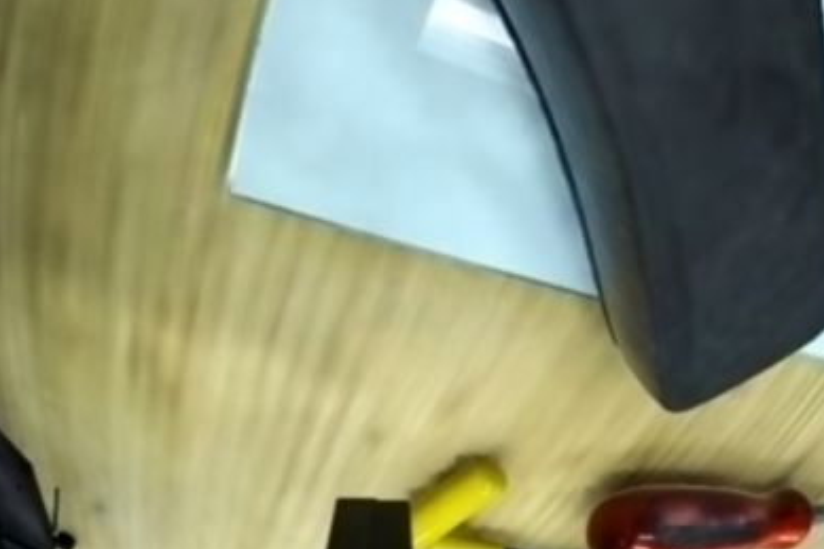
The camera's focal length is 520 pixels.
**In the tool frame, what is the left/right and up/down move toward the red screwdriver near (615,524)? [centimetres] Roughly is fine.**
right by 7 cm / down by 4 cm

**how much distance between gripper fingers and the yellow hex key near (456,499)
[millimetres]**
~66 mm

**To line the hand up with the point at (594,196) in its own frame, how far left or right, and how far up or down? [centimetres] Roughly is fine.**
right by 4 cm / up by 6 cm

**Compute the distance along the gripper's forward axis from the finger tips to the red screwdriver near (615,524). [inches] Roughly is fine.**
~2 in

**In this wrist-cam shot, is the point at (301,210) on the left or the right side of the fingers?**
left

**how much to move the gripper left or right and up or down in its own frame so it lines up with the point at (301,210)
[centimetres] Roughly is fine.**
left by 2 cm / up by 6 cm

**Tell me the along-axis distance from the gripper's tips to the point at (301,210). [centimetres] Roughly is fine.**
~3 cm

